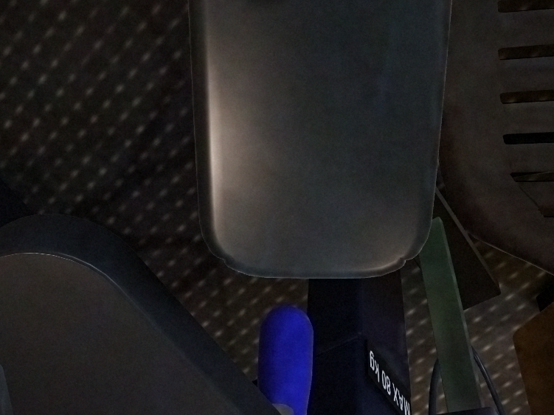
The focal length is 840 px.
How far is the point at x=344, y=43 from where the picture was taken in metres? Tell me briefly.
About 0.162 m.
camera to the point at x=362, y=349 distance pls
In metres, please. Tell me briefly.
Estimated at 0.558 m.
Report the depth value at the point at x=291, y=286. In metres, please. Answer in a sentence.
The depth is 1.061 m.
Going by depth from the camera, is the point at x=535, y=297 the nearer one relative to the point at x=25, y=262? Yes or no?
No.
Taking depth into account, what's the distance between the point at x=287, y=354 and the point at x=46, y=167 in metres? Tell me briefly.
Close to 0.678 m.
